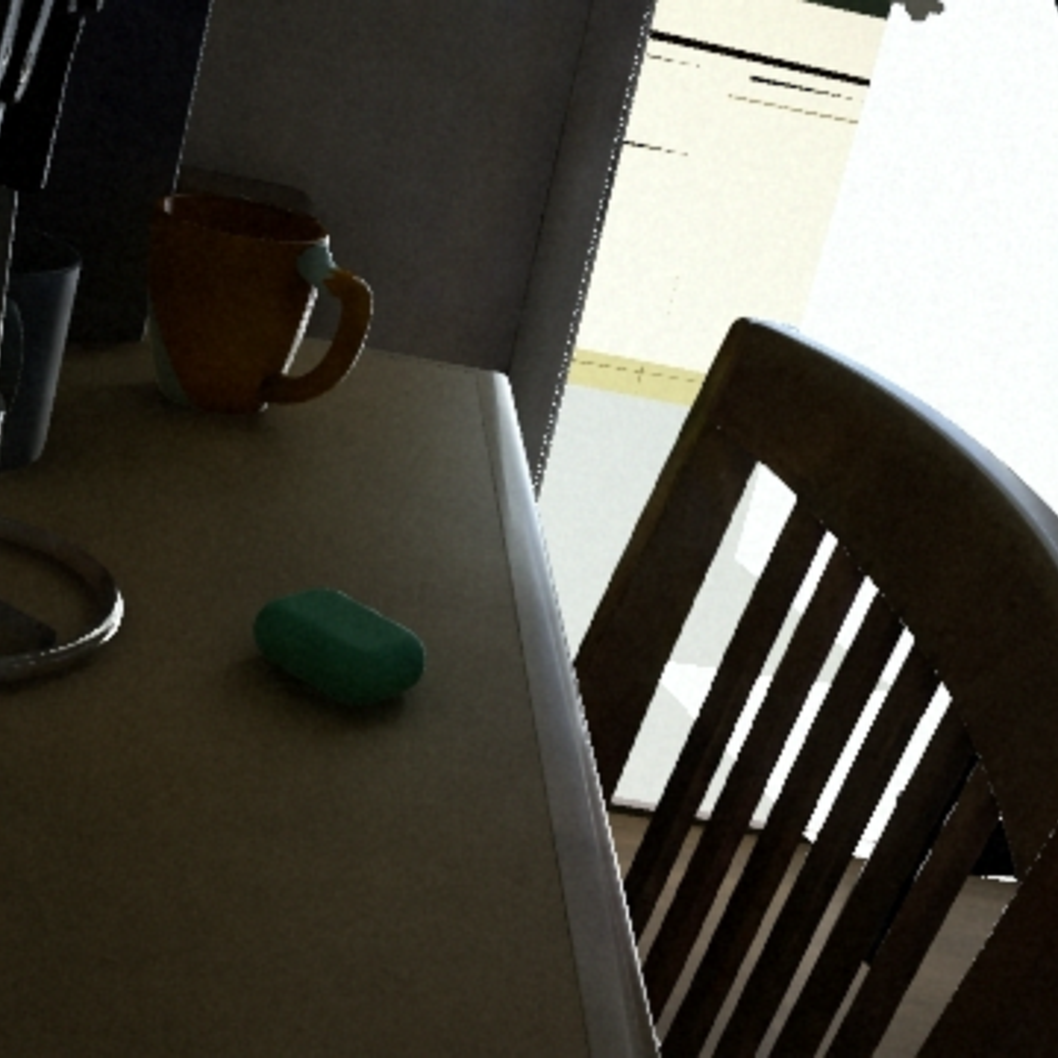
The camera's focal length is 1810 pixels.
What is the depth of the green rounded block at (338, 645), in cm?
64.6
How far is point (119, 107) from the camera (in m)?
0.895
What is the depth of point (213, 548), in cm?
73.7
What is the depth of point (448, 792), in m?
0.593
